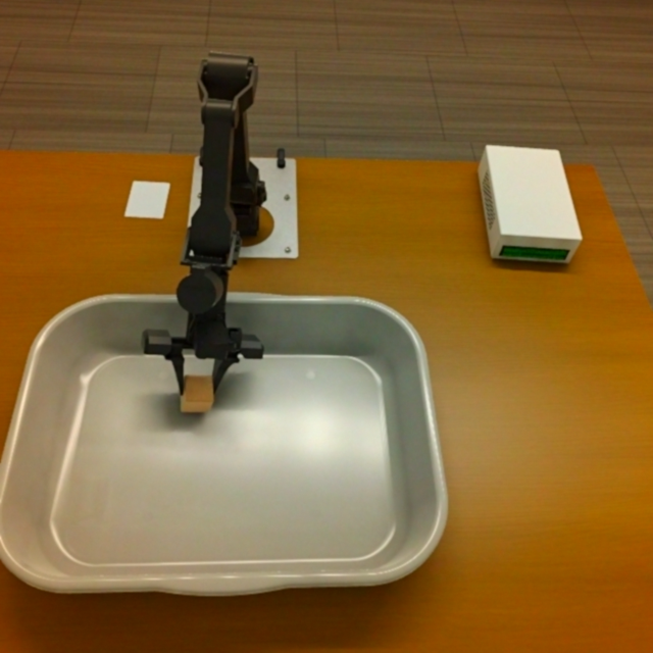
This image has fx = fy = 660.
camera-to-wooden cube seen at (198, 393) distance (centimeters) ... 104.6
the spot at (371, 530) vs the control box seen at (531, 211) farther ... control box seen at (531, 211)
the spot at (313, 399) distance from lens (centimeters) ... 112.2
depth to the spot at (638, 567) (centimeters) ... 99.7
